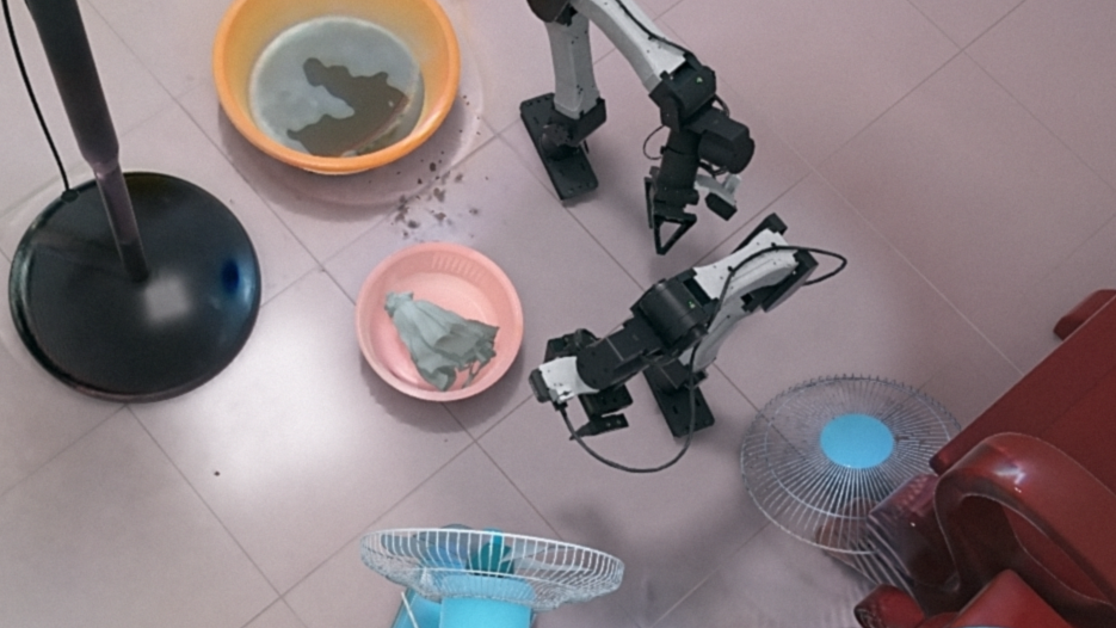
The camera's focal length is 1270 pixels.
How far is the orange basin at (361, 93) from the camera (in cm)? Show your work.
True size ≈ 41.5 cm
Opposite edges: (212, 65), (460, 65)
Apparent size = 460 − 212 = 248 px
Distance from the camera = focal length × true size / apparent size = 1270 × 41.5 / 248 = 212.5 cm
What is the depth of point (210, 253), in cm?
208.1
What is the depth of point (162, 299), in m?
2.04
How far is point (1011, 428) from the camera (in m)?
1.80
